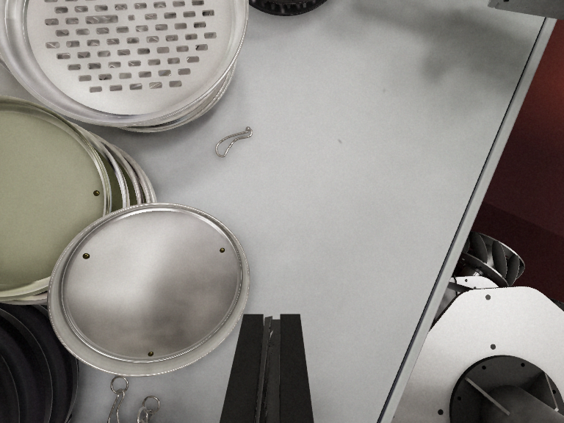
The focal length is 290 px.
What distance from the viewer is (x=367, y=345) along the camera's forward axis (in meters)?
0.268

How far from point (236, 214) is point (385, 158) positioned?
0.501ft

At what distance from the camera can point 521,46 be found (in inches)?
11.35

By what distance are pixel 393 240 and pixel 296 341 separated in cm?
21.7

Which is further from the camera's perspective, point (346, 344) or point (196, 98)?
point (346, 344)

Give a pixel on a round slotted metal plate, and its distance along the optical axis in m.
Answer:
(45, 66), 0.181 m

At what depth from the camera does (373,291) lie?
10.67 inches

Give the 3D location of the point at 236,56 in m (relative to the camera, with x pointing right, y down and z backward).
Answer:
(-0.028, -0.094, -0.176)

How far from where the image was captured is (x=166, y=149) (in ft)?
0.916

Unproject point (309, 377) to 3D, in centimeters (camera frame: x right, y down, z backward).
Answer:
(2.5, 15.2, -26.5)

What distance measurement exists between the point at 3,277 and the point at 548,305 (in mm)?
943

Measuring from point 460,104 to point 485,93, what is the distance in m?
0.027

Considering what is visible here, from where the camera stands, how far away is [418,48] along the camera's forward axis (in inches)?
11.32

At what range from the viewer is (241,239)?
27.4cm

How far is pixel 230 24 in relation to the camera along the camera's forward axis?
0.622 feet

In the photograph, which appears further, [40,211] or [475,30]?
[475,30]

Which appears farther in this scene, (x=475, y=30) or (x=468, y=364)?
(x=468, y=364)

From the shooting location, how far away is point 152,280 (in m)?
0.235
